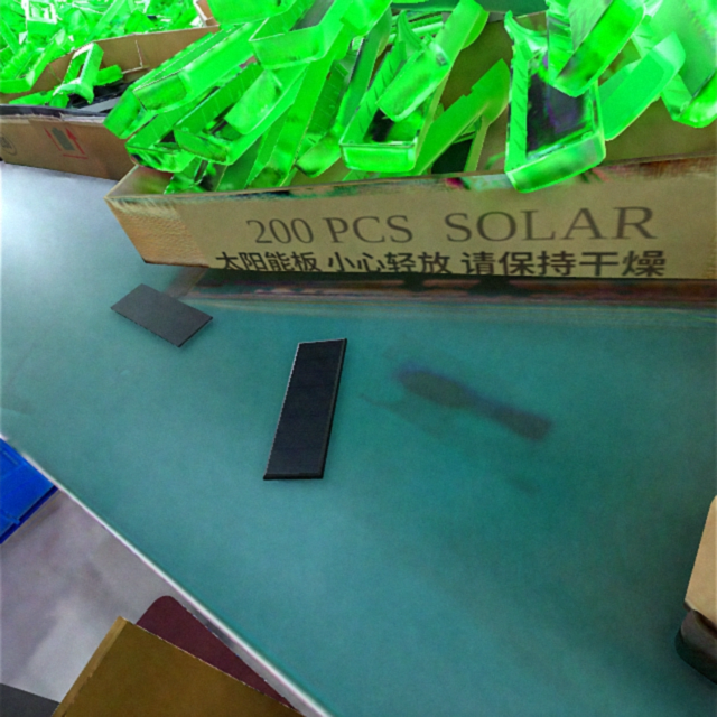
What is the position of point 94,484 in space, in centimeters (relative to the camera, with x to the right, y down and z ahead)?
(-14.4, 6.9, 28.8)

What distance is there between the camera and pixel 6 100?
0.688 meters

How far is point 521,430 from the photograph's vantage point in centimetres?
24.5

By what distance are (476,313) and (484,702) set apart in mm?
193

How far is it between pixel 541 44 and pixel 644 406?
0.238 meters

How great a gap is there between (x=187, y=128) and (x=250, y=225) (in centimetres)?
7.5

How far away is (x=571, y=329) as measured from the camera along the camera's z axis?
0.915ft

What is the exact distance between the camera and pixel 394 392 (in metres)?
0.280

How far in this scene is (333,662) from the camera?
0.198 metres

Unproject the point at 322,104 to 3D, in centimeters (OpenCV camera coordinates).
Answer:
(-2.5, -17.5, 36.2)

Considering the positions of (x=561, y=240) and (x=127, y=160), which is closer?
(x=561, y=240)

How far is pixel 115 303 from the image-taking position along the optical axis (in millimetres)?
409

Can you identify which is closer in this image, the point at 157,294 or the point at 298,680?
the point at 298,680

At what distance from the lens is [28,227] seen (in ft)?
1.812

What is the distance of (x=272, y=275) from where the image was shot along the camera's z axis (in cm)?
38.2

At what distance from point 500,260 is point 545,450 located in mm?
106

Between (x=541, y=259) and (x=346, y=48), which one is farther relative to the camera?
(x=346, y=48)
